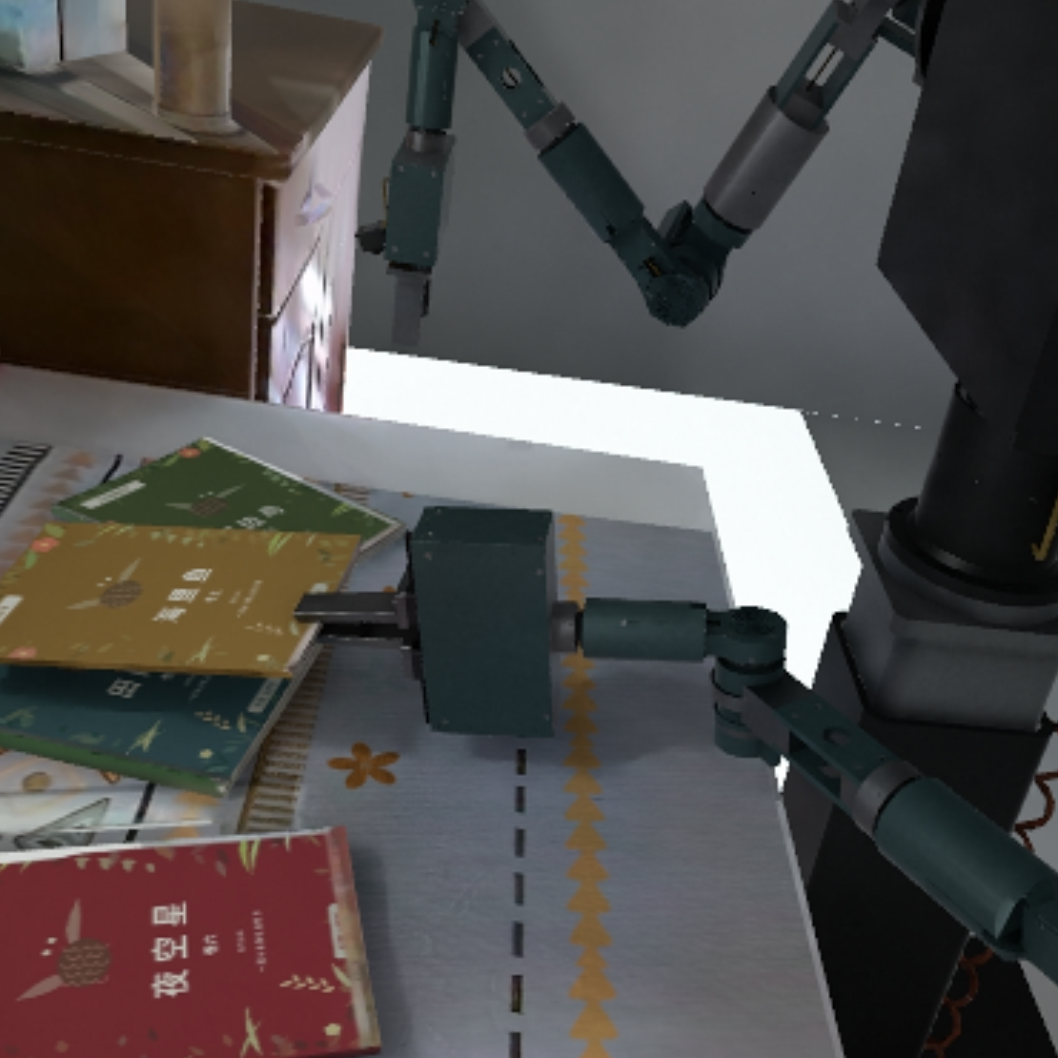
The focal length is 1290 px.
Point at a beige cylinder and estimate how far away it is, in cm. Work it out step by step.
Location: (204, 101)
Endpoints: (154, 58), (231, 58)
Span in pixels = 231 − 154 = 77 px
True span ≈ 7.1 cm
Distance = focal length × true span ÷ span in pixels = 1290 × 7.1 ÷ 77 = 118.9 cm
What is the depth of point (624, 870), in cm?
83.1
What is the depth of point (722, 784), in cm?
92.4
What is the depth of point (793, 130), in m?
1.14
